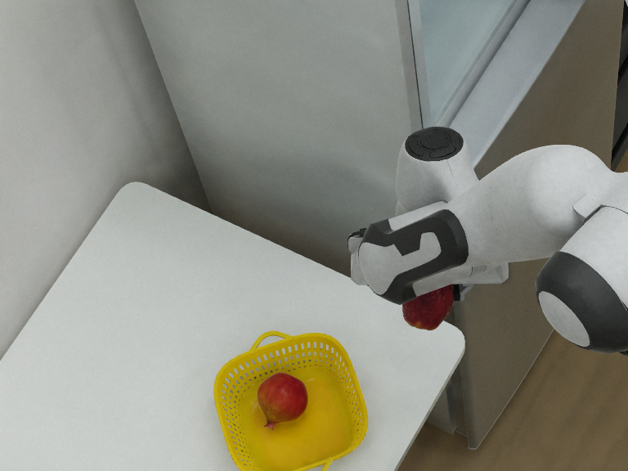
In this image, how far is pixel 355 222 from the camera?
8.091 ft

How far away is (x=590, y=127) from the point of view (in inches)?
105.12

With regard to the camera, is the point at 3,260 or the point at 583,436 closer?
the point at 3,260

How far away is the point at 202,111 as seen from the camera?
7.982ft

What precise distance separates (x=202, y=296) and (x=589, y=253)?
104.1 centimetres

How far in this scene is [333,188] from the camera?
2.402m

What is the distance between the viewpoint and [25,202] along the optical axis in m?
2.366

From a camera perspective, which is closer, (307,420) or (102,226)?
(307,420)

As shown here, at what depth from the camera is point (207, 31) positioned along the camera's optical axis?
219.1 cm

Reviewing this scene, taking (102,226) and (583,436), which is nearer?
(102,226)

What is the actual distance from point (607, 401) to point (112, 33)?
1255mm

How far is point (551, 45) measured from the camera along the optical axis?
88.87 inches

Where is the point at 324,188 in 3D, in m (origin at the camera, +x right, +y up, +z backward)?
(0.015, 0.069, -2.421)

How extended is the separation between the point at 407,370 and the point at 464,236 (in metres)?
0.678

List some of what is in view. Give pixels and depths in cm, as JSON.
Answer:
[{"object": "pomegranate", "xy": [283, 402], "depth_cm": 229.0}, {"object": "yellow plastic basket", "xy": [332, 422], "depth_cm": 234.0}]

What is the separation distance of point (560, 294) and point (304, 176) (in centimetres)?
95.1

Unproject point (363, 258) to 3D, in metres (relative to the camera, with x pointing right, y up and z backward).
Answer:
(0.057, -0.027, -1.902)

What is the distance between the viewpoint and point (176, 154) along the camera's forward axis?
2.730m
